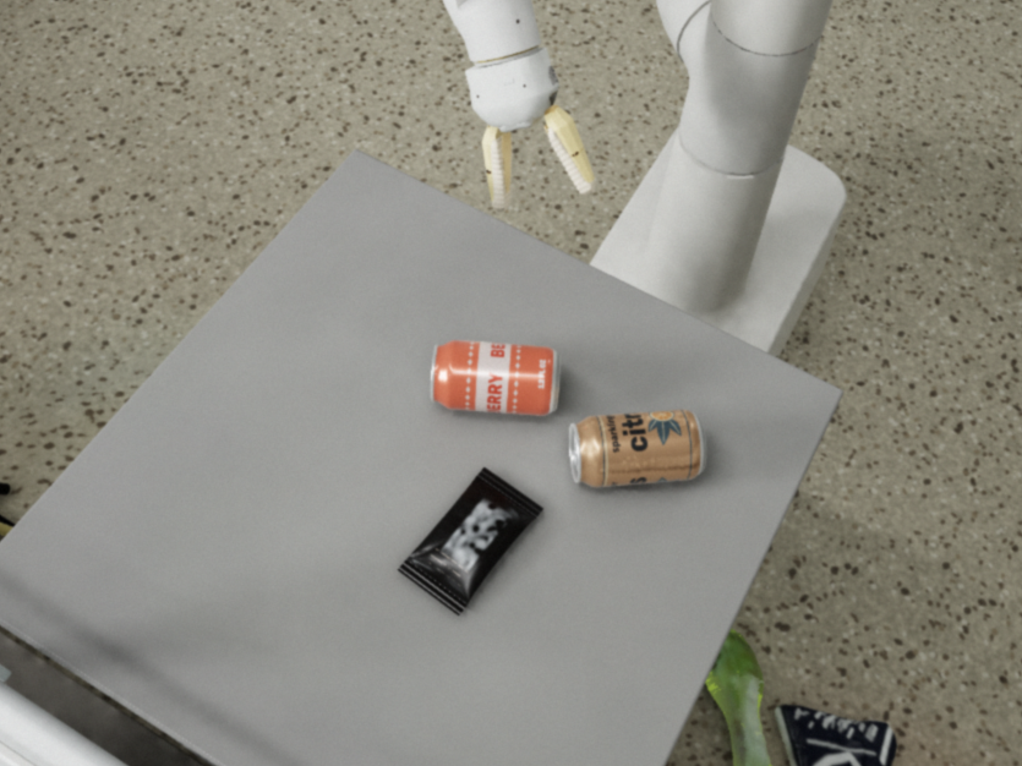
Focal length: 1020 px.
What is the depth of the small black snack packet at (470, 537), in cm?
92.3
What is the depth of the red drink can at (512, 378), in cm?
93.2
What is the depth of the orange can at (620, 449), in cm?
95.3
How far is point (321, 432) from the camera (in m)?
0.951
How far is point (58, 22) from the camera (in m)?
2.374
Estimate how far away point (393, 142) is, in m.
2.267
